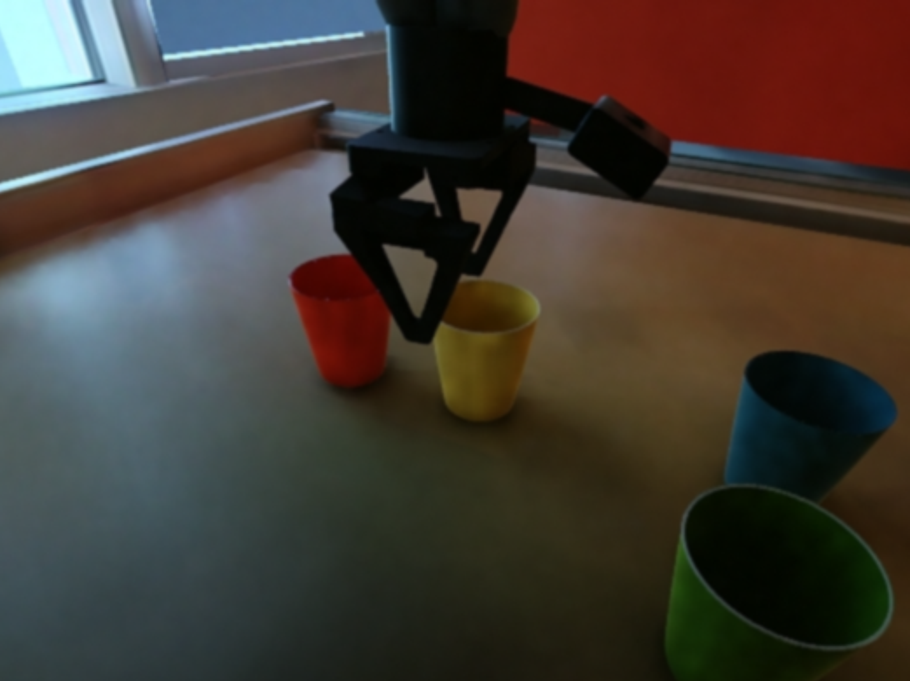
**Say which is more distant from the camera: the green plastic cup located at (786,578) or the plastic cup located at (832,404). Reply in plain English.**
The plastic cup is farther.

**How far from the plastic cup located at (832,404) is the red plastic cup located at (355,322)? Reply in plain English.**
Roughly 31.8 centimeters.

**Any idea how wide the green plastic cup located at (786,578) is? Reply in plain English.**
Looks like 9.9 centimeters.

